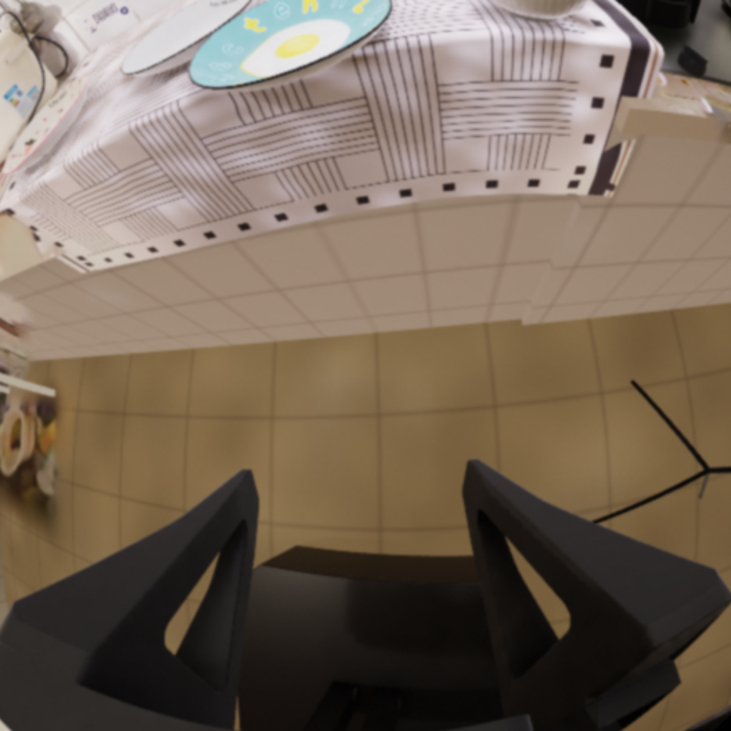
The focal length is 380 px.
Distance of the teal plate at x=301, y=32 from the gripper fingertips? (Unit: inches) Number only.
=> 15.4
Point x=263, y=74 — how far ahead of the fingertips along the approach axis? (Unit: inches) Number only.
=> 10.3
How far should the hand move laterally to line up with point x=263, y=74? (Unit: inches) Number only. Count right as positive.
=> -3.0
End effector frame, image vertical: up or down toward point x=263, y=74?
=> up
